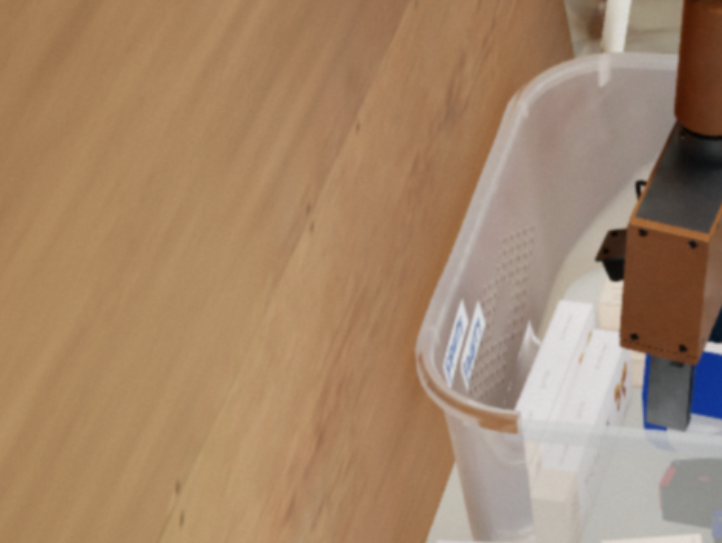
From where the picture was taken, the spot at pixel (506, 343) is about 5.2 ft away.
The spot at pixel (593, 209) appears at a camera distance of 5.6 ft.
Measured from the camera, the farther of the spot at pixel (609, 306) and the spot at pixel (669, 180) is the spot at pixel (609, 306).
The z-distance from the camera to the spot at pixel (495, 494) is 4.8 ft.
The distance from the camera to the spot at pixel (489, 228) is 5.1 ft.
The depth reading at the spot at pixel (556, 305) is 5.5 ft.
